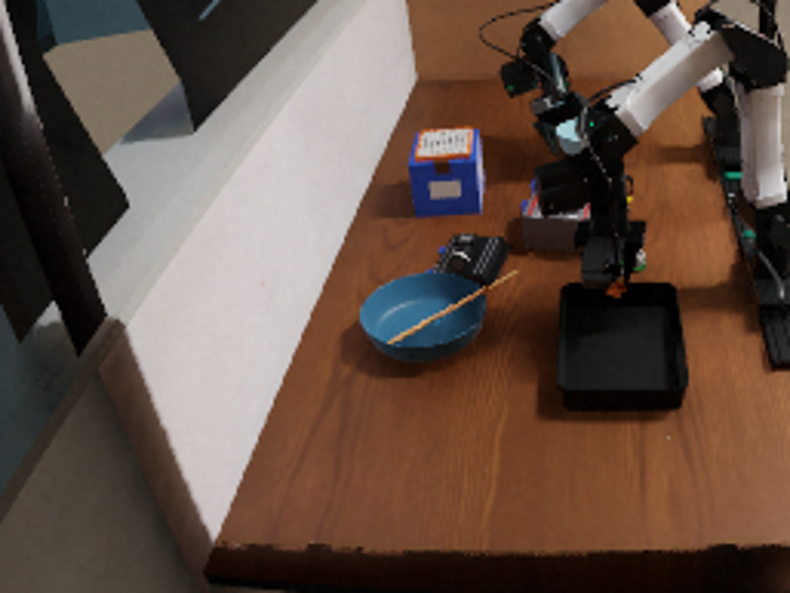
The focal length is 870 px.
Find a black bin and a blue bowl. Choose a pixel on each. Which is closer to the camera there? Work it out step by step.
Black bin: pixel (600, 367), depth ≈ 126.4 cm
Blue bowl: pixel (465, 324), depth ≈ 139.1 cm
Compare the depths: 126.4 < 139.1
Closer: black bin
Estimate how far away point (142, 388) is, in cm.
90.1
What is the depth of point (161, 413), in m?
0.940
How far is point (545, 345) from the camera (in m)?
1.329
